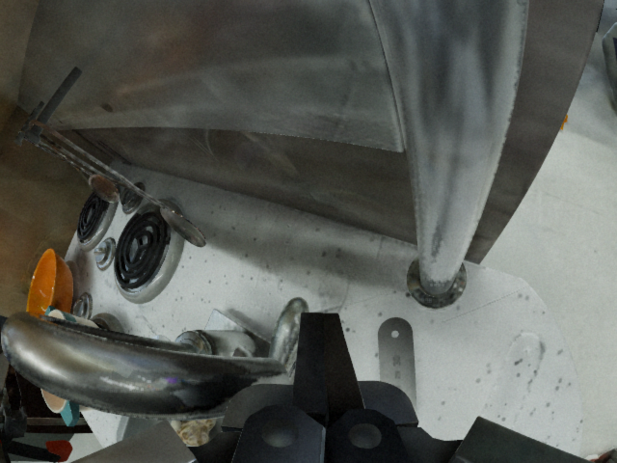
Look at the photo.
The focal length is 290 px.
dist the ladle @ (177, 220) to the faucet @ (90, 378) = 160 mm
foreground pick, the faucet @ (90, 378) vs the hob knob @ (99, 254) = The faucet
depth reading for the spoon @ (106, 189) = 286 mm
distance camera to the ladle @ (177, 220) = 188 mm
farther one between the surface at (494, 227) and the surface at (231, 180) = The surface at (231, 180)
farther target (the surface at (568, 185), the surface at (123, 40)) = The surface at (568, 185)
